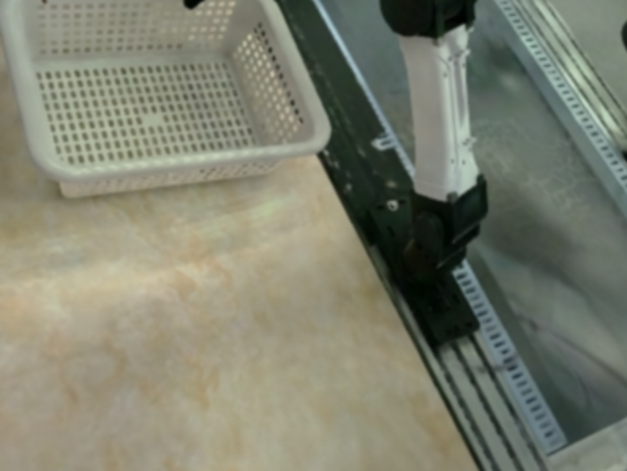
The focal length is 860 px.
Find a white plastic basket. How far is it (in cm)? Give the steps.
Location: (24, 2)
Edges: (12, 96), (302, 60)
Size in pixels = sqrt((302 - 12)**2 + (96 - 60)**2) = 292 px
Real size ~ 35.0 cm
Depth = focal length * real size / size in pixels = 860 * 35.0 / 292 = 103.1 cm
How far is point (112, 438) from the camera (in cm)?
85.0
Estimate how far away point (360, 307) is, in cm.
104.5
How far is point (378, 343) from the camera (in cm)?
102.5
